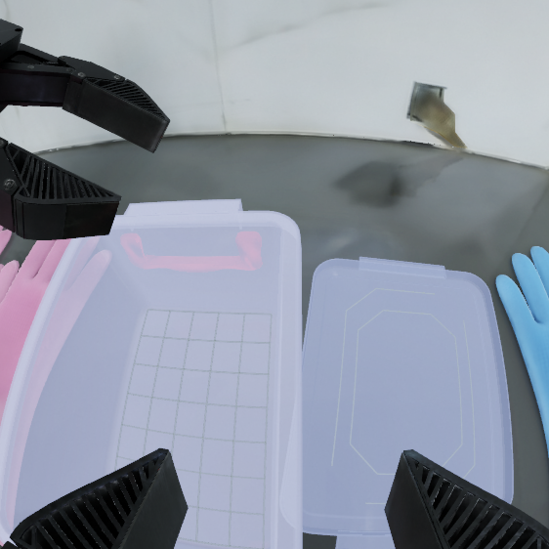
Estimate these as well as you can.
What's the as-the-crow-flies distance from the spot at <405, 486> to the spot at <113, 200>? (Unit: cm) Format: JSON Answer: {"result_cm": 14.3}
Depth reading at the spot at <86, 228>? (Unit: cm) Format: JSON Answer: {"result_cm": 12.6}
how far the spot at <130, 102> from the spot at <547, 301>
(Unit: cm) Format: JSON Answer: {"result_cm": 34.8}
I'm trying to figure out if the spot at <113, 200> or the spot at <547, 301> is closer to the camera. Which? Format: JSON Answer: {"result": "spot at <113, 200>"}
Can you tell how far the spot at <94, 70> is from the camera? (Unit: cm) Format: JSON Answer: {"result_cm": 14.6}
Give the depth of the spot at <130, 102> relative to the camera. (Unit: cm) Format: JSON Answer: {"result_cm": 15.3}
